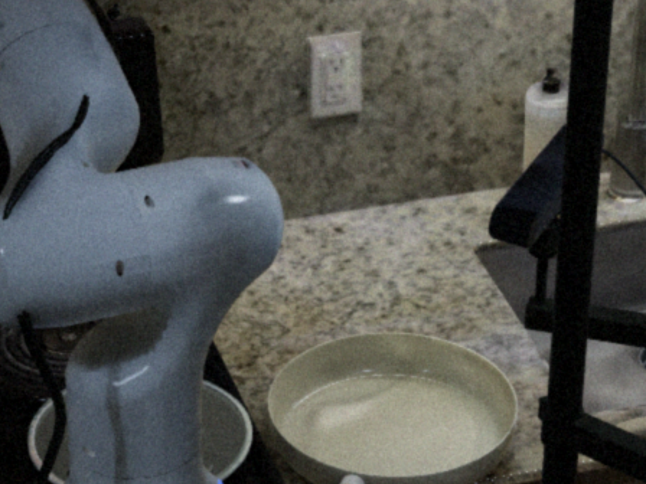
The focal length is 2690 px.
Operator: Give the depth of the spot at x=97, y=82 relative to the camera. Reply in plain English.
Robot: The picture puts the spot at x=97, y=82 at a depth of 2.17 m.
Operator: the pan at x=420, y=396 vs the spot at x=31, y=123, which is further away
Reply in plain English.
Robot: Of the pan at x=420, y=396 and the spot at x=31, y=123, the one with the larger depth is the pan at x=420, y=396.
Operator: I'd like the distance from the camera to the spot at x=619, y=254. Reply in plain English.
Robot: The spot at x=619, y=254 lies at roughly 3.54 m from the camera.
Operator: What's the as-the-crow-flies distance from the spot at x=91, y=238 to the spot at x=97, y=82? Reply in plain English.
Robot: The straight-line distance between the spot at x=91, y=238 and the spot at x=97, y=82 is 0.16 m.
Operator: I'd like to know which is nearer the camera: the spot at x=418, y=283 or the spot at x=91, y=238. Reply in plain English.
Robot: The nearer to the camera, of the spot at x=418, y=283 and the spot at x=91, y=238, is the spot at x=91, y=238.
Operator: Please report the distance between the lens and the spot at x=325, y=228. Reply in plain English.
Robot: The range from the camera to the spot at x=325, y=228 is 3.50 m.
Operator: In this picture, how far from the camera is the spot at x=479, y=59? Reply in plain English.
Robot: The z-distance from the camera to the spot at x=479, y=59 is 3.48 m.
Operator: How far off is the pan at x=420, y=396 from the spot at x=31, y=123? Reply in plain English.
Robot: In the real scene, the spot at x=31, y=123 and the pan at x=420, y=396 are separated by 1.11 m, point to point.
